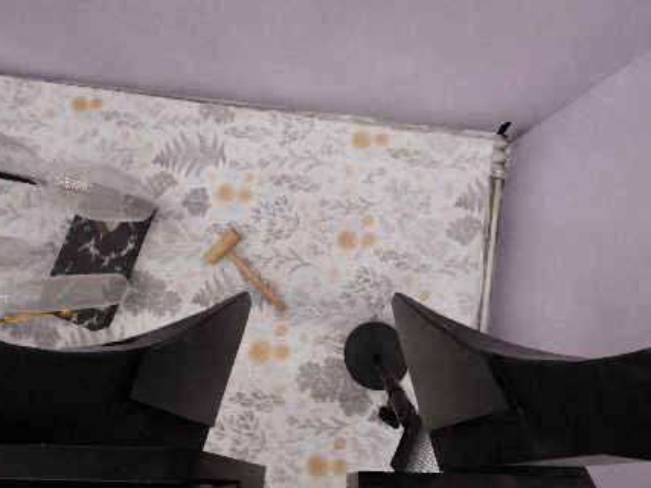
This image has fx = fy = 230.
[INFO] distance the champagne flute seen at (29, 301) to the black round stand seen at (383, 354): 19.1 inches
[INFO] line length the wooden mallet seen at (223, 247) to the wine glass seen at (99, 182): 7.5 inches
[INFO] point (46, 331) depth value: 17.9 inches
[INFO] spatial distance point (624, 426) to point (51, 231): 29.8 inches
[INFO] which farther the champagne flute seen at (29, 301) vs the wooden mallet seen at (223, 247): The wooden mallet
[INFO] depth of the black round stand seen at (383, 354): 15.9 inches
